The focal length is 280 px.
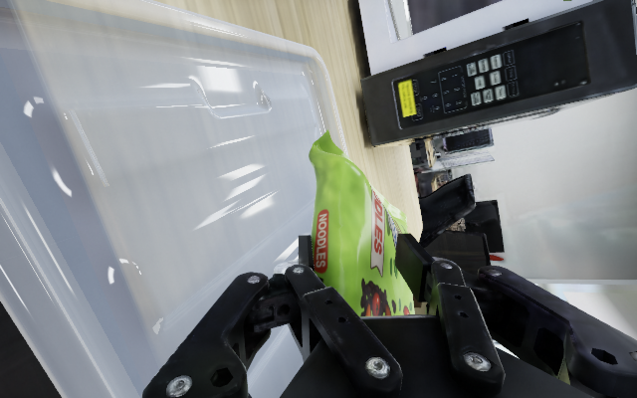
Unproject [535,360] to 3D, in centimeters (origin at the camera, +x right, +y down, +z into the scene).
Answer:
(7.9, 5.9, 10.1)

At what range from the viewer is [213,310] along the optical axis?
9.5 centimetres

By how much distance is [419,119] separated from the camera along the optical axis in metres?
0.325

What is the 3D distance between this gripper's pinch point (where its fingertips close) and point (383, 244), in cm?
2.4

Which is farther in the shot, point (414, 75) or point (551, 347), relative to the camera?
point (414, 75)

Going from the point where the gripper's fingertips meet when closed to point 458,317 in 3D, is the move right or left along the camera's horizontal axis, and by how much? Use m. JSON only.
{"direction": "right", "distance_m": 0.022}

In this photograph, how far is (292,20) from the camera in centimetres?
23.6

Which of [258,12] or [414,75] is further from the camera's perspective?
[414,75]

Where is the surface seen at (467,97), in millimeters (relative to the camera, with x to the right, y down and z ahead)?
(160, -110, 301)

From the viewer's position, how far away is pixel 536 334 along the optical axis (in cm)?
10.0

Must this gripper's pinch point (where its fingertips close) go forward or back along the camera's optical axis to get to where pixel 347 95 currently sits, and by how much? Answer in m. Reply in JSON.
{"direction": "forward", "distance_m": 0.166}

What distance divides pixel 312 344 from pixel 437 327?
1.67 inches

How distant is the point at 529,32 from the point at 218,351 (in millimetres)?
361

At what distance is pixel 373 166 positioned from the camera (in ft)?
1.301

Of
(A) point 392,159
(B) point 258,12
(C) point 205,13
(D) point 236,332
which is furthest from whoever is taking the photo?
(A) point 392,159

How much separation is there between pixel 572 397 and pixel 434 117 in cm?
29.5

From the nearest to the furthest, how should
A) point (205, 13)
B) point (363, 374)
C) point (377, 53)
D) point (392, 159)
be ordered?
point (363, 374) → point (205, 13) → point (377, 53) → point (392, 159)

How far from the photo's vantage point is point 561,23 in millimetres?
258

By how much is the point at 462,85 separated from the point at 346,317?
1.000 feet

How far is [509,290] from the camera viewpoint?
0.110 metres

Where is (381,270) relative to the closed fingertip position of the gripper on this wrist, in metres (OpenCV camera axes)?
(0.019, 0.015, 0.003)

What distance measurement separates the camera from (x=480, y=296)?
4.63 inches

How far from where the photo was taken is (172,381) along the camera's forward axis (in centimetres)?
6.9

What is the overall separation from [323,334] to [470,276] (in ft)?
0.263

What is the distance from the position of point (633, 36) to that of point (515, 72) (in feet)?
0.276

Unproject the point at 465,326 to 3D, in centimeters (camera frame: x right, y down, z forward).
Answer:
(4.3, 3.8, 8.2)

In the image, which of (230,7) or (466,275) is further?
(230,7)
